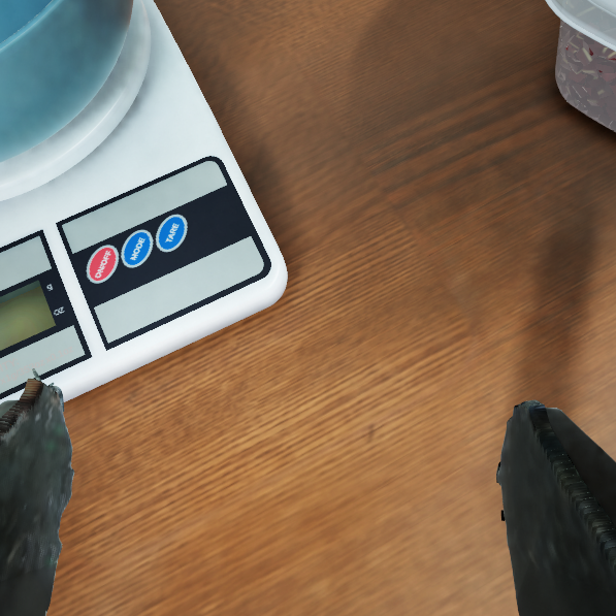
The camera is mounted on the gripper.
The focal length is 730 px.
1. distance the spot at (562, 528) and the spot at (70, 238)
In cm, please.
About 23.9 cm apart.
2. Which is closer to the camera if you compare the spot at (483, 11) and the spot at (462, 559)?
The spot at (462, 559) is the nearer one.
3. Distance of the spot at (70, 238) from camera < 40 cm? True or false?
true
